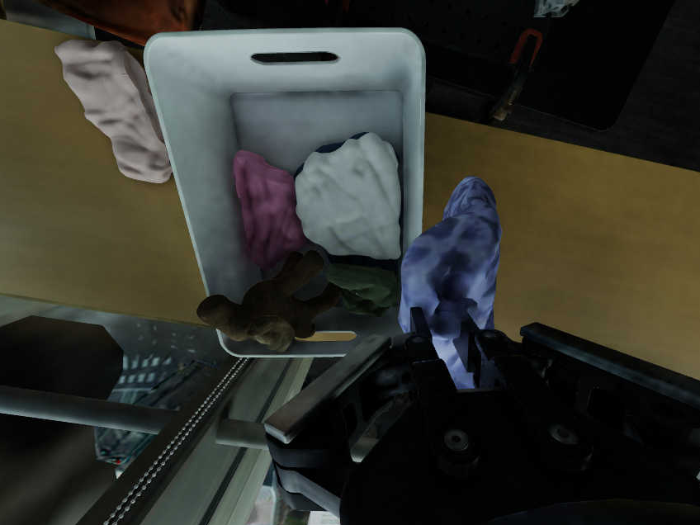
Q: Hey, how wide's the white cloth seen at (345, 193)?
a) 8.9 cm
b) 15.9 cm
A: b
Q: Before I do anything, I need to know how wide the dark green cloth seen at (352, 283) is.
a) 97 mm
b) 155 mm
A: a
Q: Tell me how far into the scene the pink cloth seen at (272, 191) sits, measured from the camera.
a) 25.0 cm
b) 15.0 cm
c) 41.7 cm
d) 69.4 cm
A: c
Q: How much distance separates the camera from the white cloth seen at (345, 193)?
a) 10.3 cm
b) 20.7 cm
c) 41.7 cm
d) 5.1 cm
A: c
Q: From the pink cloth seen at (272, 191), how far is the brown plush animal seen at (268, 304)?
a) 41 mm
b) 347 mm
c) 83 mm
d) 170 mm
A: d
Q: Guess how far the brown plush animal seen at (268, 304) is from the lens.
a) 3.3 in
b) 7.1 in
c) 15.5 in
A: c
